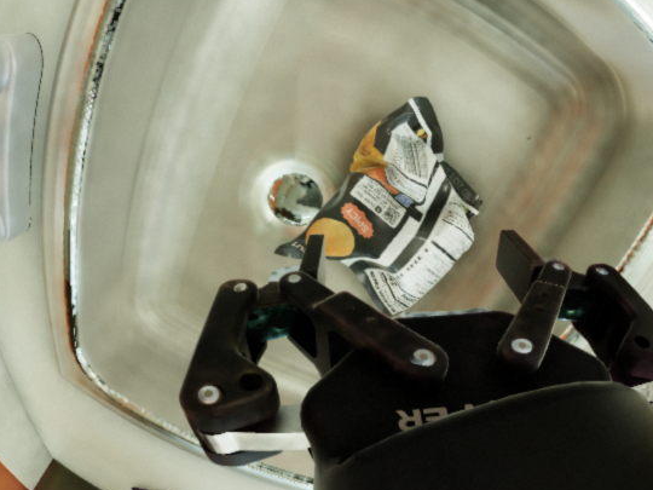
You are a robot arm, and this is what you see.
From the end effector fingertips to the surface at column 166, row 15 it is 187 mm.
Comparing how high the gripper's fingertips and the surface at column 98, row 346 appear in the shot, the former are higher.
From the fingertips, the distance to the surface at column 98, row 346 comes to 289 mm.
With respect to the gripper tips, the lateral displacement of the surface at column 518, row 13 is 79 mm to the right.
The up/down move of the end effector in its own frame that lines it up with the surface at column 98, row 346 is 128 mm down.
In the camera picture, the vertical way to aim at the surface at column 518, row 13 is up.
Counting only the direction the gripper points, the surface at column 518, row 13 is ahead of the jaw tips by 58 mm.
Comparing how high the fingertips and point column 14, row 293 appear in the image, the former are higher.
